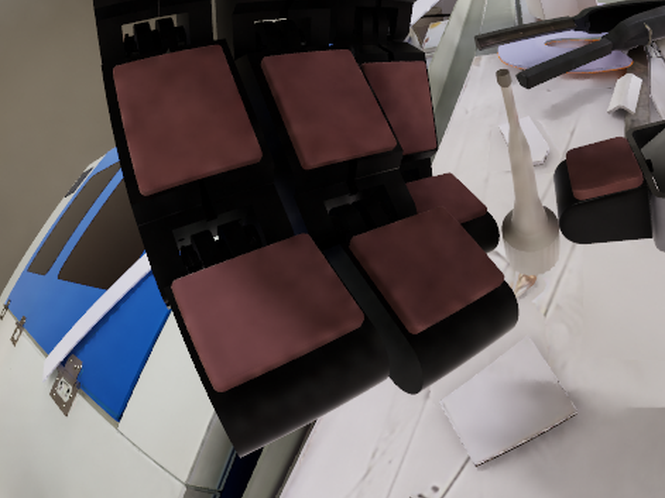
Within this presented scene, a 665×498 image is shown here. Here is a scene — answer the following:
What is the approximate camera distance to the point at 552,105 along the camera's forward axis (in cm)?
24.6

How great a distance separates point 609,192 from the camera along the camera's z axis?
0.251ft

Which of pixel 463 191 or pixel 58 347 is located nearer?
pixel 463 191

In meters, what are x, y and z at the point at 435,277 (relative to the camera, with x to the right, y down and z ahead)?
(0.018, 0.005, 0.063)

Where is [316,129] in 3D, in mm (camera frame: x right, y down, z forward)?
(-3, -25, 76)

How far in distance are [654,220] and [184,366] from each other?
0.379 metres

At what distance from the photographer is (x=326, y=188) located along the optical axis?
81 mm

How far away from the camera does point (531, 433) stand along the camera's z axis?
0.129m

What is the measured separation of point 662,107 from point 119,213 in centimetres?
93.4

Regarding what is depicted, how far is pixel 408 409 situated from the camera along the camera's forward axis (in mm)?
167

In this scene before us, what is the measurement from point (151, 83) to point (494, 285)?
0.247 feet

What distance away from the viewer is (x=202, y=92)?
0.065 metres

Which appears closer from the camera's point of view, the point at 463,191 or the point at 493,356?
the point at 463,191

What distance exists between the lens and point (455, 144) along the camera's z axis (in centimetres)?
26.8

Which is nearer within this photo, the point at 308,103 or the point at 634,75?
the point at 308,103

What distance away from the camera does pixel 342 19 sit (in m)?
0.098

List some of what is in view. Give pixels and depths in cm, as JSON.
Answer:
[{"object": "white rectangular offcut", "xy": [496, 408], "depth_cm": 14.4}, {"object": "white strip", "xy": [100, 309], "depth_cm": 49.7}]

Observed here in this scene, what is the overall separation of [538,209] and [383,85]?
56 mm
